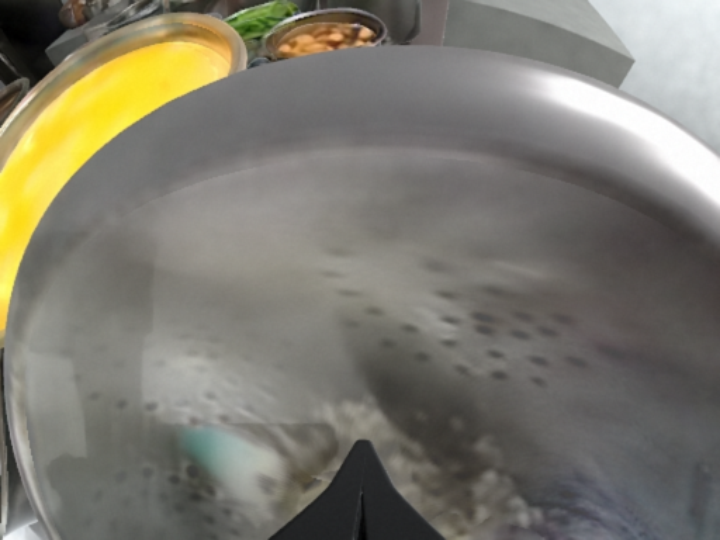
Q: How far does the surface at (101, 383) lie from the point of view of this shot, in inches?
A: Depth: 3in.
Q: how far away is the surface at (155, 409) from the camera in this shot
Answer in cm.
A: I'd say 10cm.
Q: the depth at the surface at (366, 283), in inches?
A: 3in, roughly.
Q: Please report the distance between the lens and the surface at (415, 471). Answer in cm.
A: It's about 11cm away.
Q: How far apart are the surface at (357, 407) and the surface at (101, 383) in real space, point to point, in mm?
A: I'd say 88mm.
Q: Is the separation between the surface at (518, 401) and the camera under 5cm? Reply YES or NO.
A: NO
